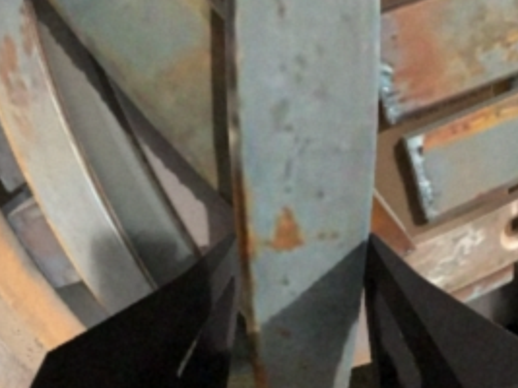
* **tool tip to the flat bar at <101, 237> (centimetres):** 10.1
* **fingertip-to-rusty metal bar at <425, 72> displacement (centimetres; positive means left and up and forward):** -4.6, 5.1, 3.7
